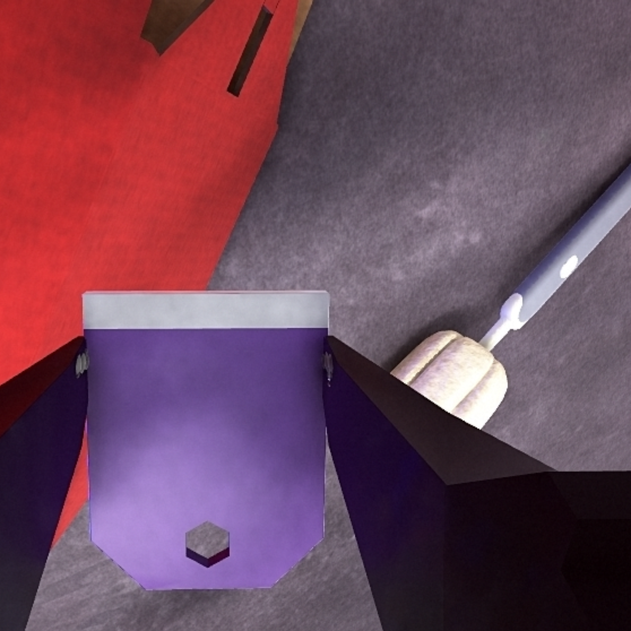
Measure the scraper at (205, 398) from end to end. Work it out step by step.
Actual size ≈ 6.2 cm
Opposite edges: (205, 290), (205, 589)
Apparent size = 589 − 290 = 299 px
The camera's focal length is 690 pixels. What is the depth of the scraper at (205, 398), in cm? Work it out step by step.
Depth = focal length × actual size / apparent size = 690 × 6.2 / 299 = 14.3 cm
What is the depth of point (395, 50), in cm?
30.0
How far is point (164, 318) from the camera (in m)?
0.14
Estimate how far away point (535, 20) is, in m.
0.33
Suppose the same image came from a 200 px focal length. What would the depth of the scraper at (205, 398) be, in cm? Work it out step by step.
Depth = focal length × actual size / apparent size = 200 × 6.2 / 299 = 4.1 cm
